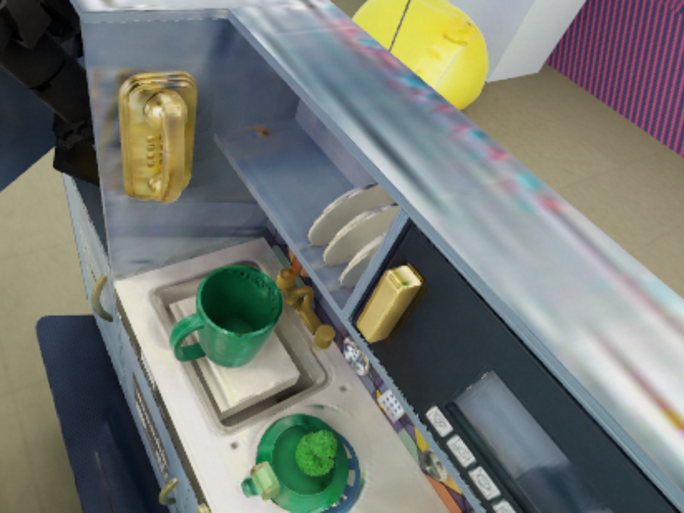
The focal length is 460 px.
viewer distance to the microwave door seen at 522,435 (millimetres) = 291
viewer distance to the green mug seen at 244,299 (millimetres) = 579
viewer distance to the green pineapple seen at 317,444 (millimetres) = 462
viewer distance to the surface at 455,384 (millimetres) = 308
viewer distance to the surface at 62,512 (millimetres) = 1114
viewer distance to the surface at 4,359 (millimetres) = 1289
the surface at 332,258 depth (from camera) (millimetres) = 412
